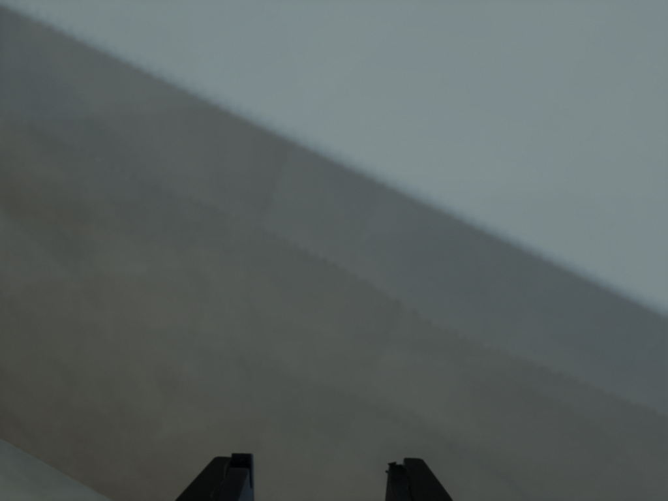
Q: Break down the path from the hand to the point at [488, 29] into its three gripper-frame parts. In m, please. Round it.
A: It's 0.03 m right, 0.05 m up and 0.06 m forward.
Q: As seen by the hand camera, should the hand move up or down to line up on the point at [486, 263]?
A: Up, as the camera sees it.
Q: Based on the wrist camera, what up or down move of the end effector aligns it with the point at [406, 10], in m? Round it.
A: 0.05 m up in the tool frame.
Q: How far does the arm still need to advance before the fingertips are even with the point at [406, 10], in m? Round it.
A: The point at [406, 10]: 0.06 m.
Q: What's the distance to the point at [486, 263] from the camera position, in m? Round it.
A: It's about 0.10 m away.
